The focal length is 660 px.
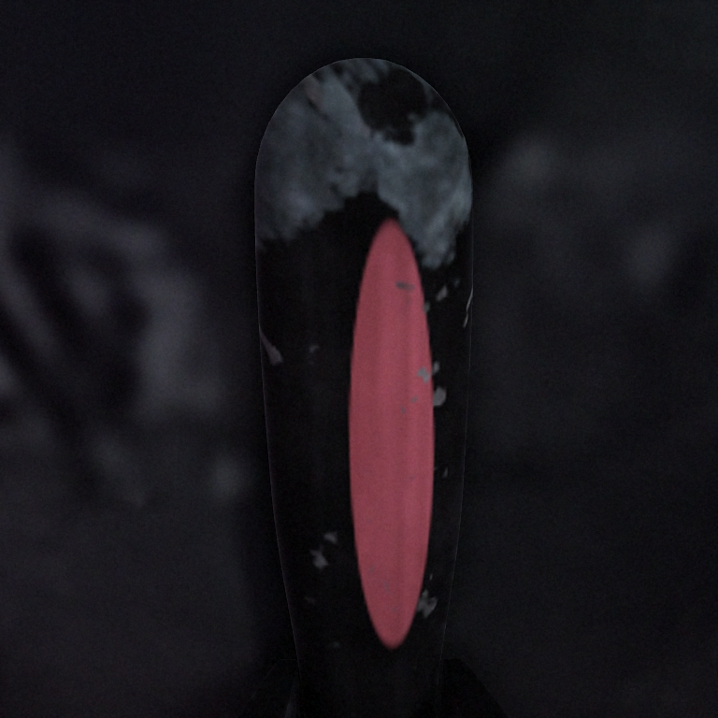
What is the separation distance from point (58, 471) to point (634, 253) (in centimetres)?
9.3

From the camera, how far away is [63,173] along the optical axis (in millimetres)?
96

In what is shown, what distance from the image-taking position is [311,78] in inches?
3.16

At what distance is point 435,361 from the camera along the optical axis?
81 millimetres

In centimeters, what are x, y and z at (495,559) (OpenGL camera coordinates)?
(2.2, -3.2, -10.5)

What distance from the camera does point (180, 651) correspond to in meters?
0.106

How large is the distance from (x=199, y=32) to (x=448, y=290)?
52 millimetres

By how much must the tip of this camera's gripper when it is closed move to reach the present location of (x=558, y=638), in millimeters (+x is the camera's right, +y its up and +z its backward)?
(30, 6, -6)

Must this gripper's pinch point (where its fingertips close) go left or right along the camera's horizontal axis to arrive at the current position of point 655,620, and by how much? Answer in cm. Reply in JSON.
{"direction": "right", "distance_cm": 4.6}

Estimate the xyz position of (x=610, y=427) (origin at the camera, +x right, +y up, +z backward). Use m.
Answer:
(0.039, -0.011, -0.102)

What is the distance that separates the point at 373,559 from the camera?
0.084 meters

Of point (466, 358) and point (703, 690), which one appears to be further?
point (703, 690)

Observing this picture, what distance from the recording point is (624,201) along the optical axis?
0.319 ft

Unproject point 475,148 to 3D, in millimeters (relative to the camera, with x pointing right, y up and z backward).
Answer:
(17, 31, -96)

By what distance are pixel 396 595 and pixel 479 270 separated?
0.156ft

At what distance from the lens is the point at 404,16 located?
0.094m

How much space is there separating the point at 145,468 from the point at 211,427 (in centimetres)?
1.2

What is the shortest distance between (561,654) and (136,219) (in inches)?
3.74

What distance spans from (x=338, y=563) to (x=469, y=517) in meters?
0.028

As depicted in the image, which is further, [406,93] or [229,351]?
[229,351]

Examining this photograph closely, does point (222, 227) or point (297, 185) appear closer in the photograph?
point (297, 185)

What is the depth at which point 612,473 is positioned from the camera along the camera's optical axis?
0.103 metres

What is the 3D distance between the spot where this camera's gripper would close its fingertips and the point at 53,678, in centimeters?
5.1

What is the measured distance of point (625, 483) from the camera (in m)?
0.103
